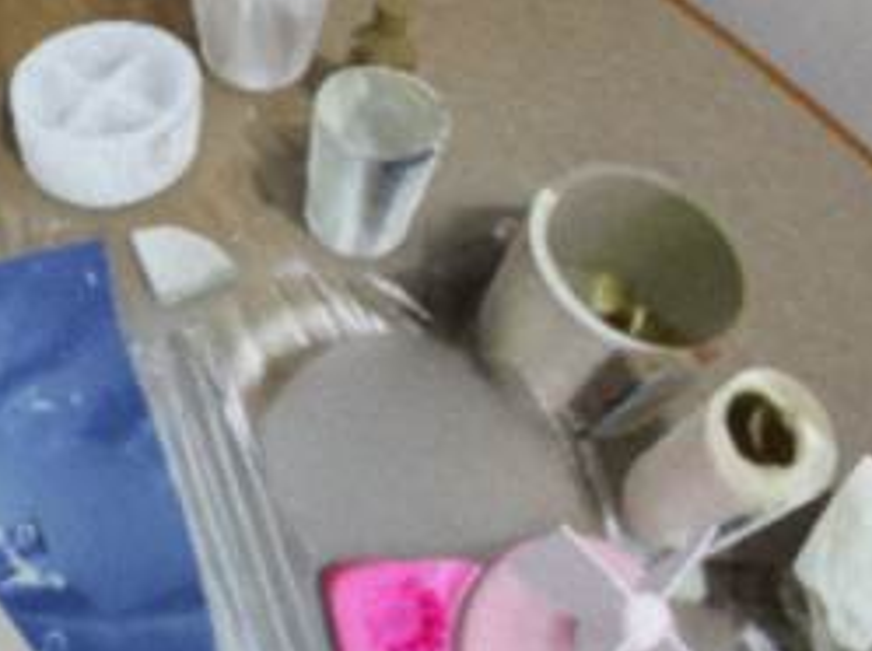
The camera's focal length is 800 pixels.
width of the translucent glass container at (390, 131) (m)? A rough figure will do. Just the number. -> 0.05
Quick question, how long is the translucent glass container at (390, 131) (m)? A rough figure will do. Just the number. -> 0.09
Work out how far the pink disc translucent fins at (534, 628) is from the camera's viewpoint. [m] A rough figure will do. Just the number. -> 0.25
